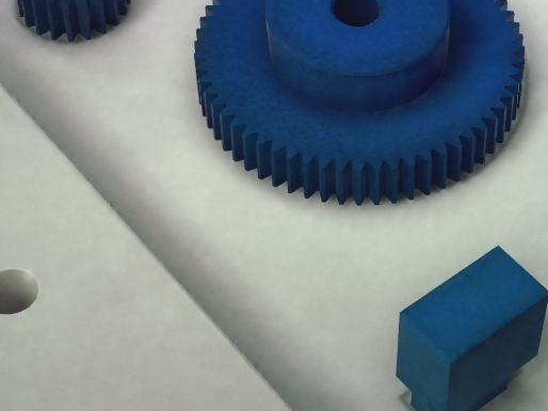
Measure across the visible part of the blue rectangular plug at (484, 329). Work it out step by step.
True span ≈ 2.8 cm
Endpoints: (405, 384), (545, 288)
Apparent span = √((545 - 405)² + (384 - 288)²) = 170 px
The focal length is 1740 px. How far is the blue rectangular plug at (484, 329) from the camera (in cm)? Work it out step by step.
Depth = focal length · true span / apparent span = 1740 · 2.8 / 170 = 28.7 cm
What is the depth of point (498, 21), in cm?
33.1
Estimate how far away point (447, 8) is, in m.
0.319
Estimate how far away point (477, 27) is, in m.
0.330
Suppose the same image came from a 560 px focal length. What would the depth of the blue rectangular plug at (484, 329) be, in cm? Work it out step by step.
Depth = focal length · true span / apparent span = 560 · 2.8 / 170 = 9.2 cm
